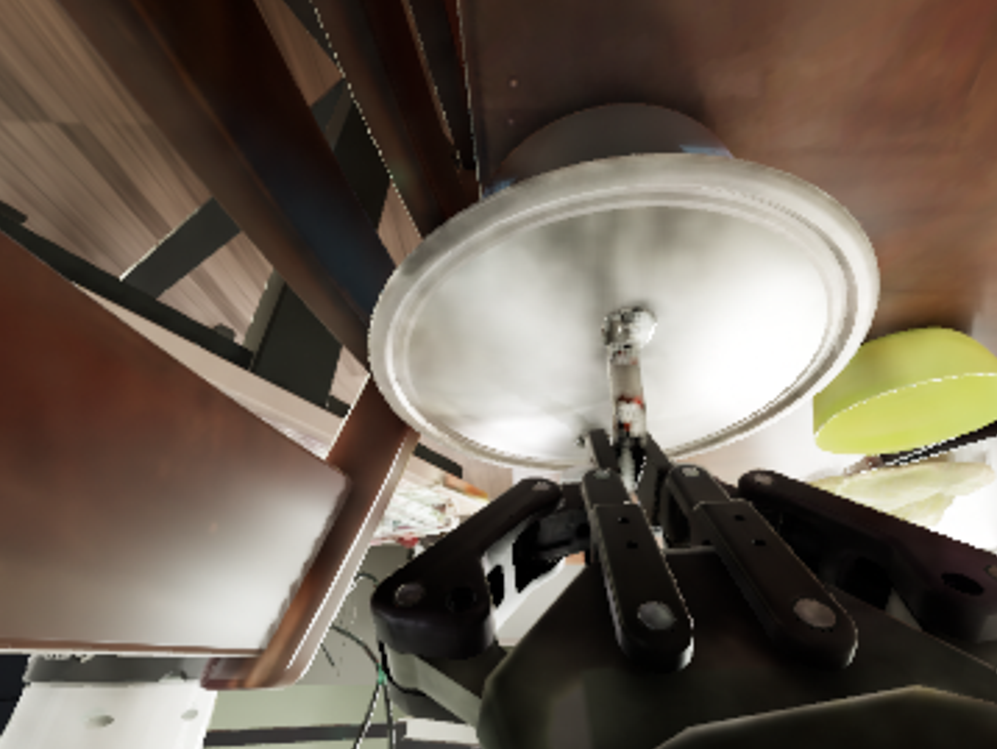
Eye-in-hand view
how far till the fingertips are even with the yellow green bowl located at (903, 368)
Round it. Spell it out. Eleven centimetres
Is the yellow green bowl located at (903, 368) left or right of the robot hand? Right
